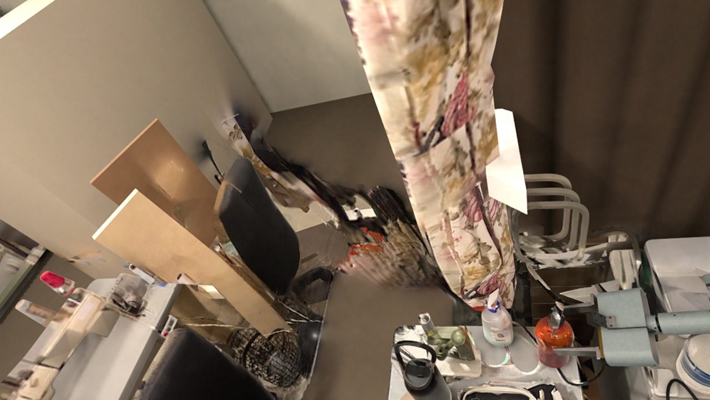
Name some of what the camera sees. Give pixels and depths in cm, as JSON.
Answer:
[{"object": "white spray bottle", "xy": [494, 329], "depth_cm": 100.3}, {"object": "embroidery hoop", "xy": [516, 389], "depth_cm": 93.6}]

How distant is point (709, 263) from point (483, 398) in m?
0.597

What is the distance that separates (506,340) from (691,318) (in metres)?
0.409

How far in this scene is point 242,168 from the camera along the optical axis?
1.567m

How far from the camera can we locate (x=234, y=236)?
1476 mm

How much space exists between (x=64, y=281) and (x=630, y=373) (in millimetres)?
2054

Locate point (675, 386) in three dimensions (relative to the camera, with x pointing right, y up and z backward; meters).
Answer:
(0.677, -0.393, -0.833)

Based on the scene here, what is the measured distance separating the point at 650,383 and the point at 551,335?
0.235m

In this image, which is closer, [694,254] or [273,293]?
[694,254]

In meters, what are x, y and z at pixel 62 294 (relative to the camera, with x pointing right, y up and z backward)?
(-1.239, -0.400, -1.668)

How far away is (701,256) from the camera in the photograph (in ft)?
2.958

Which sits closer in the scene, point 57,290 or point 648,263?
point 648,263

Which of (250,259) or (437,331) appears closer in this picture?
(437,331)

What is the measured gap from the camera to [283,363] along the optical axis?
198.8cm

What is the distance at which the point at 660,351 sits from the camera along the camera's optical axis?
89.2 centimetres

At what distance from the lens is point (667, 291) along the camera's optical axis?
2.881 ft

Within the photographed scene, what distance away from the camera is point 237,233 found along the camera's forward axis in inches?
58.41

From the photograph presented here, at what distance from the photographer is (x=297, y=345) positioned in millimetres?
1880
